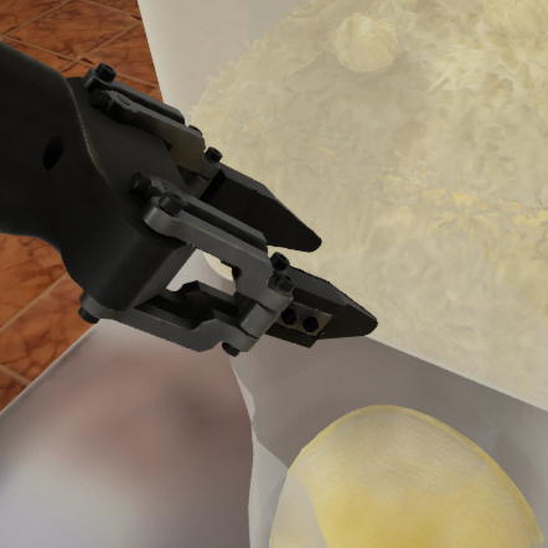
Operator: Which of the point at <305, 291> and the point at <55, 151> is at the greater distance from the camera?
Robot: point at <305, 291>
Operator: What is the depth separation between the point at <87, 216> and the point at <423, 520>, the farther of the two (mm)?
Robot: 103
Operator: Compute the depth of the point at <311, 284> in camera coordinates. [mm]
Robot: 260
Operator: The point at <518, 521> vs the point at <128, 213>, which is nearer the lens?
Robot: point at <128, 213>
Operator: how far is the point at <55, 151> from the point at <311, 284> in real life
[mm]
Robot: 93
Operator: Length of the straight line joining the point at <423, 520> and the point at <128, 213> (mm)?
Robot: 182
Operator: Can you measure the point at <518, 521> to the point at <87, 216> (mm)?
Robot: 225
